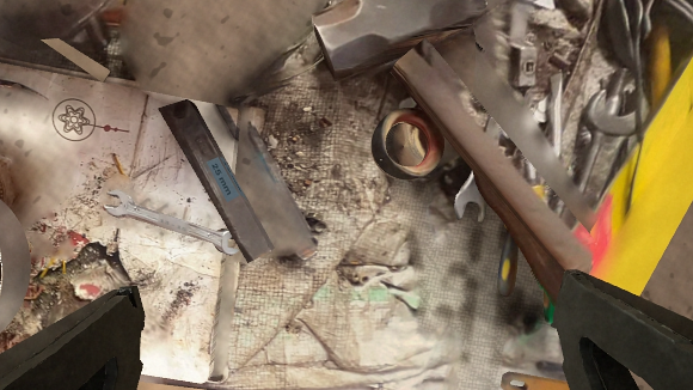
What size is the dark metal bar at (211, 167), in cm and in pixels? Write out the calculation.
True size ~ 13.7 cm
Edge pixels: (174, 102), (262, 254)
Apparent size = sqrt((262 - 174)**2 + (254 - 102)**2) = 176 px
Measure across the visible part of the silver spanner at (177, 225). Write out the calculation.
True size ~ 9.3 cm
Edge pixels: (119, 204), (227, 244)
Apparent size = sqrt((227 - 119)**2 + (244 - 204)**2) = 115 px
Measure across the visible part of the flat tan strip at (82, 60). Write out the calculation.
True size ~ 5.8 cm
Edge pixels: (50, 39), (107, 77)
Apparent size = sqrt((107 - 50)**2 + (77 - 39)**2) = 69 px
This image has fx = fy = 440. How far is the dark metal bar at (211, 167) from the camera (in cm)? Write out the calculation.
Depth = focal length * true size / apparent size = 440 * 13.7 / 176 = 34.2 cm
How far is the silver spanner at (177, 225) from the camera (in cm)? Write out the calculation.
Depth = focal length * true size / apparent size = 440 * 9.3 / 115 = 35.6 cm
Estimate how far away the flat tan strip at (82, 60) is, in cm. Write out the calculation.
Depth = focal length * true size / apparent size = 440 * 5.8 / 69 = 37.0 cm
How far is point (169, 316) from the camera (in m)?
0.36
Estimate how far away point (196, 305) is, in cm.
35.9
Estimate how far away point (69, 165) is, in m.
0.36
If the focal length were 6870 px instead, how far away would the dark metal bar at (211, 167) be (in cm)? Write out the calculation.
Depth = focal length * true size / apparent size = 6870 * 13.7 / 176 = 534.8 cm
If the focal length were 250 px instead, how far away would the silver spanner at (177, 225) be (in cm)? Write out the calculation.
Depth = focal length * true size / apparent size = 250 * 9.3 / 115 = 20.2 cm
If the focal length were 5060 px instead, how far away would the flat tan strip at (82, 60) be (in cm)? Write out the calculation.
Depth = focal length * true size / apparent size = 5060 * 5.8 / 69 = 425.3 cm
